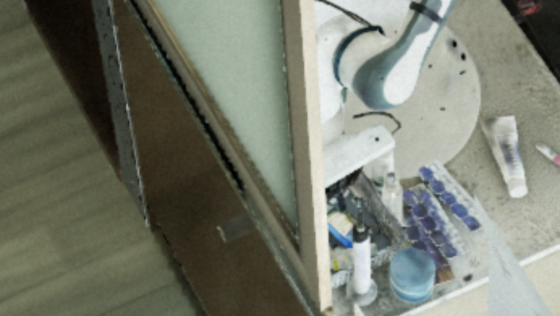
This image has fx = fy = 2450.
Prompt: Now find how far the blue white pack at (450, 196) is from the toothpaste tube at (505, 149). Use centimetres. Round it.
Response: ~13 cm.

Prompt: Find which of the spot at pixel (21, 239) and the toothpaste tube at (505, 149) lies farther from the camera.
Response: The spot at pixel (21, 239).

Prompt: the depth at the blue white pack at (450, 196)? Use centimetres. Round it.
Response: ~397 cm.

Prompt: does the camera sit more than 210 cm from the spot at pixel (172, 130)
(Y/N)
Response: Y.

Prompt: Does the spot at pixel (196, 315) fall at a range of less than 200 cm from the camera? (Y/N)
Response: N.

